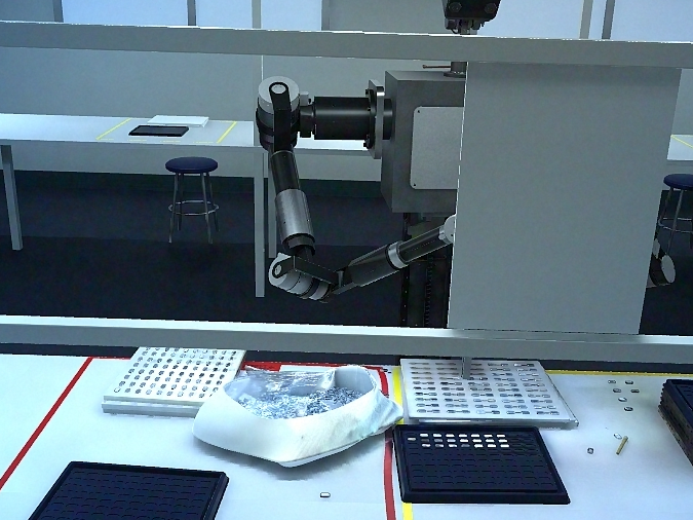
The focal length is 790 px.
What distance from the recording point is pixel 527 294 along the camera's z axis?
874 millimetres

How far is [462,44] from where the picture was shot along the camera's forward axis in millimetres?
762

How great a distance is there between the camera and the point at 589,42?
75.9 cm

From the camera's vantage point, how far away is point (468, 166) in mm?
827

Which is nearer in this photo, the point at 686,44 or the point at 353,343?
the point at 686,44

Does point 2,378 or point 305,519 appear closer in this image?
point 305,519

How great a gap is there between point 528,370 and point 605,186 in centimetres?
79.1

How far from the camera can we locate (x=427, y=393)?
1461mm

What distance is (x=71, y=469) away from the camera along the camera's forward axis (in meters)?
1.231

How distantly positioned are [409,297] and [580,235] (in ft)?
4.084

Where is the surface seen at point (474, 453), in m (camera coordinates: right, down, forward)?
(0.211, 0.319, 1.294)

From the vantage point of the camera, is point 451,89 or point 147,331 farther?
point 451,89

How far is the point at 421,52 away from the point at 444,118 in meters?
0.882

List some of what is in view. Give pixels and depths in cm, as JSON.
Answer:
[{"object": "flat rectangular slab", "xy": [447, 401], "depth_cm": 143.4}, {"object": "dark slotted tray", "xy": [530, 475], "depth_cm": 124.1}]

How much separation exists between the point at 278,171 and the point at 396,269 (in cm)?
38.1

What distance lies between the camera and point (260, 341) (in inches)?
34.35

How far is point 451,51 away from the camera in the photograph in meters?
0.764

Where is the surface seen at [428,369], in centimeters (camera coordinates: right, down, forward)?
(16.2, 21.6, 154.9)
